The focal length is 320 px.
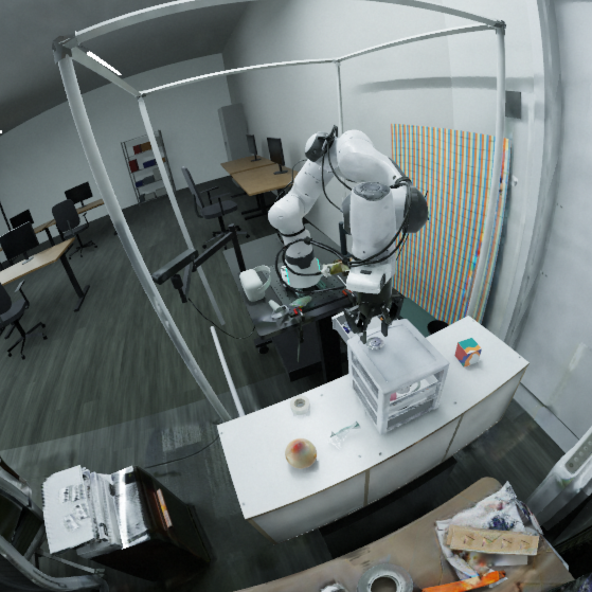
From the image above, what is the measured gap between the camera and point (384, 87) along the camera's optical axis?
5.724 ft

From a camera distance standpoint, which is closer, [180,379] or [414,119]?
[414,119]

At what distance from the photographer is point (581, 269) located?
3.322 feet

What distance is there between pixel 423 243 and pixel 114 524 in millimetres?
2169

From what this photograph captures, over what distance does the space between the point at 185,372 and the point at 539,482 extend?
93.28 inches

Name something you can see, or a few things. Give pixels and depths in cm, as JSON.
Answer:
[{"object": "air purifier", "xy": [584, 465], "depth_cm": 71.3}, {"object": "black box", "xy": [157, 516], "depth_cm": 94.3}, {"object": "white printed cloth", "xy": [496, 505], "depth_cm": 54.5}, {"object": "headset", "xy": [252, 289], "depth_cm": 137.1}]

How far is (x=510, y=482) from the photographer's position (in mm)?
1149

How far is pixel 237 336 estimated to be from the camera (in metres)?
2.486

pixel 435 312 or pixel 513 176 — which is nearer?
pixel 513 176

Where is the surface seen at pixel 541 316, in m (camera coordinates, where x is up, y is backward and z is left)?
(-0.104, -1.316, -1.276)

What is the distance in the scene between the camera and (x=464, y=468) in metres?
1.297

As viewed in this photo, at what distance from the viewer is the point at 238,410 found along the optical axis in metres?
1.835

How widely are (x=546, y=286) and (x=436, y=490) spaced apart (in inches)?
43.10

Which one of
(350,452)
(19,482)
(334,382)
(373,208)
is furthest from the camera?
(19,482)

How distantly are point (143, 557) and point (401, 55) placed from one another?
2800mm

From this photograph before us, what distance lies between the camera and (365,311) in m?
0.670

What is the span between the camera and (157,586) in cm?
96.9

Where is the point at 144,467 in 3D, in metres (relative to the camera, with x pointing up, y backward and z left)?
(-1.020, -1.567, 0.907)
